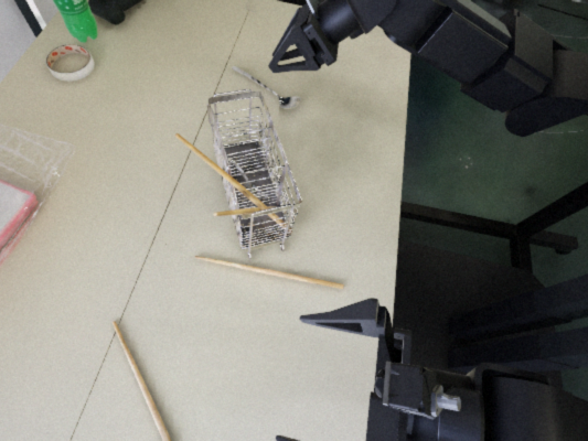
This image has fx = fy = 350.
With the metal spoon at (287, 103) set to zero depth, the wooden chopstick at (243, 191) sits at -10.6 inches.
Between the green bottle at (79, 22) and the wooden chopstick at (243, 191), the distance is 22.0 inches.
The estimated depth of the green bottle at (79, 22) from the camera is 26.6 inches.
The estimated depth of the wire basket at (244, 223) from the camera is 22.1 inches.
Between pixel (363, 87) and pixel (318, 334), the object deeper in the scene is pixel (363, 87).
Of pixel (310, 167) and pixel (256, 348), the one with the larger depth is pixel (310, 167).
